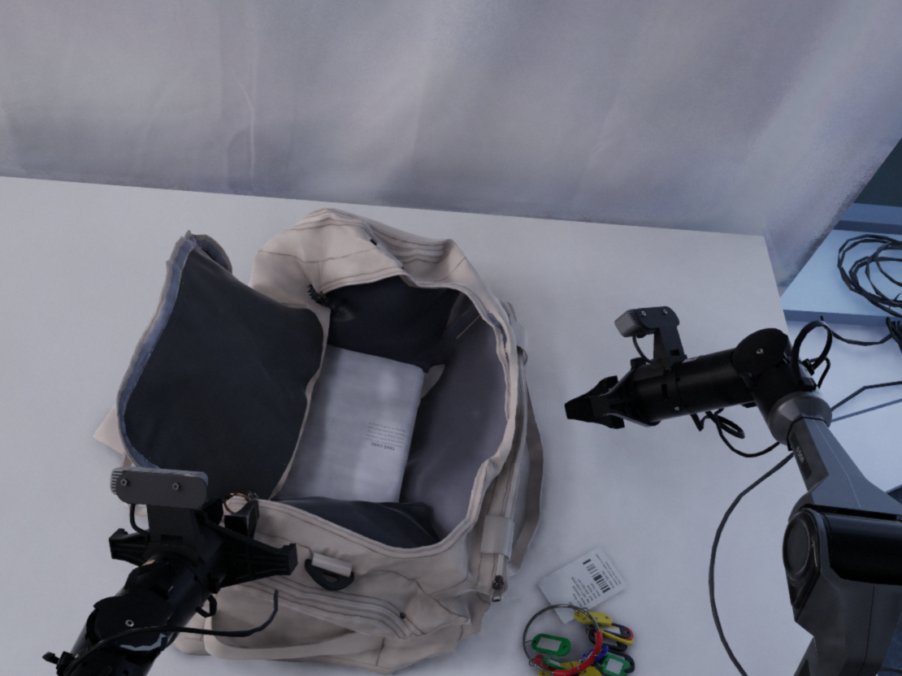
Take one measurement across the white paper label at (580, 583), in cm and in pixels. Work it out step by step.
Real size ≈ 5.5 cm
Endpoints: (569, 563), (594, 606)
Size in the image = sqrt((594 - 569)^2 + (606 - 563)^2) = 50 px
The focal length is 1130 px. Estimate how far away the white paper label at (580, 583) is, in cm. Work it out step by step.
Depth = focal length * real size / size in the image = 1130 * 5.5 / 50 = 124.3 cm
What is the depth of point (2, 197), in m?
1.36
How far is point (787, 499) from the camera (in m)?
1.35
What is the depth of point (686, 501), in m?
1.32
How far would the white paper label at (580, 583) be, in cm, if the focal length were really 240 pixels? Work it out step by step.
Depth = focal length * real size / size in the image = 240 * 5.5 / 50 = 26.4 cm
